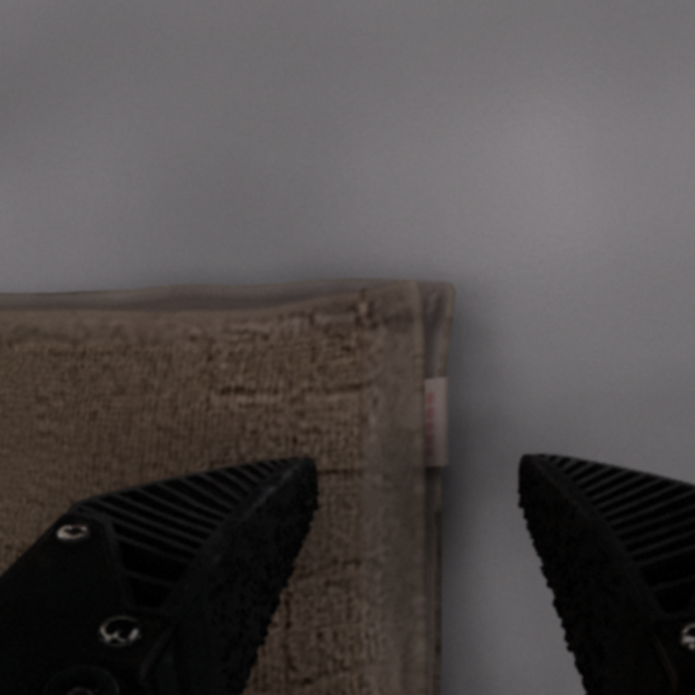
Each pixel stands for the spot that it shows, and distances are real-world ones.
Q: How far does the point at (643, 601) sit from the point at (264, 208)? Don't use digits.
A: one hundred ninety-three millimetres
Q: Using depth, how far is the point at (595, 433) from the point at (664, 84)? Don't use digits.
A: one hundred fifty-two millimetres
Q: How far off is the point at (664, 84) from whoever took this picture? Don't use digits.
A: two hundred forty millimetres
Q: What's the camera's distance to the point at (264, 208)? Don't use digits.
A: two hundred thirty-six millimetres
Q: Give an estimate of the distance between the point at (153, 86) and the point at (318, 22). Don't use digits.
A: seventy-eight millimetres
